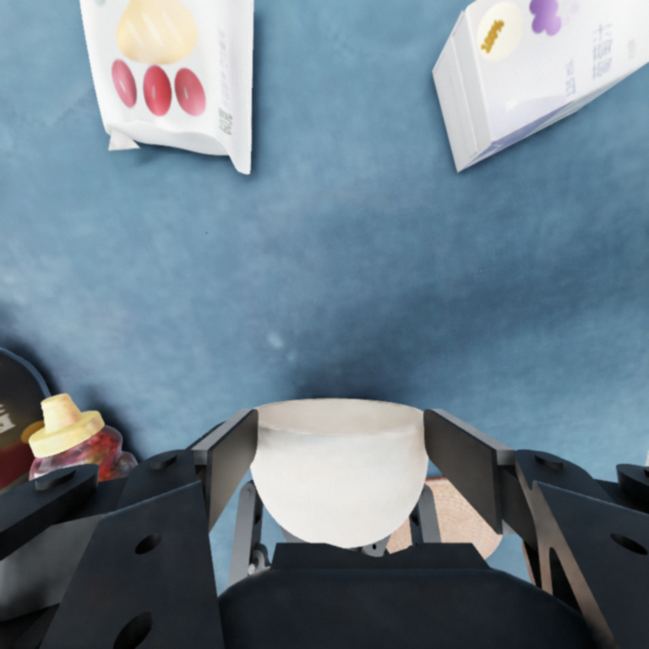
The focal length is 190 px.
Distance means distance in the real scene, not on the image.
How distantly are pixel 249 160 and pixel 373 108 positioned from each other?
9.6cm

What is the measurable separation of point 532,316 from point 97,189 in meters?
0.375

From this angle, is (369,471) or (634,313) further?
(634,313)

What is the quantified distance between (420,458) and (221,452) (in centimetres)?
8.5

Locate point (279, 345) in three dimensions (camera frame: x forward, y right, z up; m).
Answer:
(0.176, -0.042, -0.019)

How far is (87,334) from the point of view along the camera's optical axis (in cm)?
17.7

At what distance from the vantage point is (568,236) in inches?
5.93

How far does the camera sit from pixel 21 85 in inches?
5.32

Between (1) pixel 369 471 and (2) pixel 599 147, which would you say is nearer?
(1) pixel 369 471

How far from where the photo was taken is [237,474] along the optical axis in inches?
2.74

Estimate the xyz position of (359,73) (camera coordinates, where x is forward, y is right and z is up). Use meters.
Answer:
(0.130, 0.024, 0.172)

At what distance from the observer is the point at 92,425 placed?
0.173 metres

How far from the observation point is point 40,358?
184 mm

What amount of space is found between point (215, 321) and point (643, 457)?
0.455 m

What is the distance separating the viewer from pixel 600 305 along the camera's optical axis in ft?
0.533

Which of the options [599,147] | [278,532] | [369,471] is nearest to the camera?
[369,471]

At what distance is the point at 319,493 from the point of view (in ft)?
0.245
